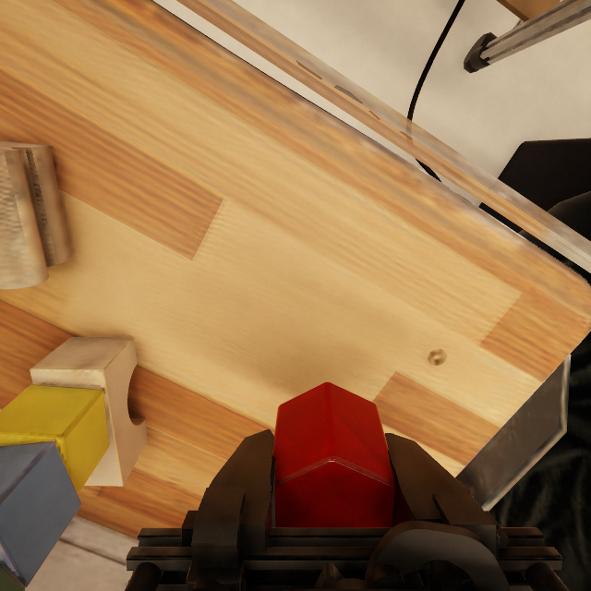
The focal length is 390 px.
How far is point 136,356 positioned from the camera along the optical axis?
0.185 metres

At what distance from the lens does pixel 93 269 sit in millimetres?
172

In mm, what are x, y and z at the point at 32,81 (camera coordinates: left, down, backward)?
(98, -80, -147)

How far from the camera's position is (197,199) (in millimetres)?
161

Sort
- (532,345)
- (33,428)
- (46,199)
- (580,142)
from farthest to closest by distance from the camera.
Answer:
(580,142), (532,345), (46,199), (33,428)

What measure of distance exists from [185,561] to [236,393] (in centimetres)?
10.3

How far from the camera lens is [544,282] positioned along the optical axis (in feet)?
0.567

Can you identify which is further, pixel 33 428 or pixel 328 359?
pixel 328 359

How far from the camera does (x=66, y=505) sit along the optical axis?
131mm

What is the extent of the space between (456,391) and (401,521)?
0.335 ft

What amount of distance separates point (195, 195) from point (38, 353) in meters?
0.109

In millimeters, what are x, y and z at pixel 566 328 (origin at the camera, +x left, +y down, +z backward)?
(-124, 15, -180)

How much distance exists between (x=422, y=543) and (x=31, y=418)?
5.15 inches

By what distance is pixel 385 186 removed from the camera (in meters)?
0.159

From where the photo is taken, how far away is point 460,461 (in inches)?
8.14

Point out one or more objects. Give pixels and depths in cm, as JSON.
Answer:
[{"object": "yellow block", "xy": [76, 412], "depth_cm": 14.2}, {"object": "natural wood block", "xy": [74, 368], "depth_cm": 15.5}]

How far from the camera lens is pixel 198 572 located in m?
0.086

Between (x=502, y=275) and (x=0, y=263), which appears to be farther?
(x=502, y=275)
